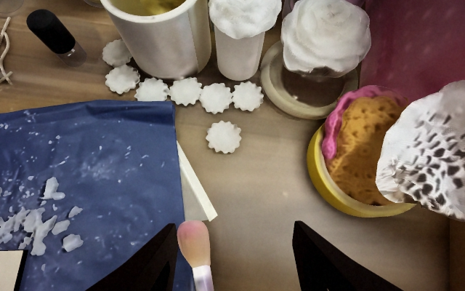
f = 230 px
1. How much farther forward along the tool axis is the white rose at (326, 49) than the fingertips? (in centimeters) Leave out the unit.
11
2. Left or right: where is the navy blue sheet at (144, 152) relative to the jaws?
left
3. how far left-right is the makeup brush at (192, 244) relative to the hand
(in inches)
left: 1
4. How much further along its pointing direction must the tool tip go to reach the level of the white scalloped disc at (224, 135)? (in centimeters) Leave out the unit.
11
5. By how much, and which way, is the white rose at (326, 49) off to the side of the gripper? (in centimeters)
right: 7
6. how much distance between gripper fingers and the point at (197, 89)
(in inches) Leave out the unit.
6
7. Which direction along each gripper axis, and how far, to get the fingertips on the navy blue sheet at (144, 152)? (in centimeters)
left: 8, down: 1, forward: 11
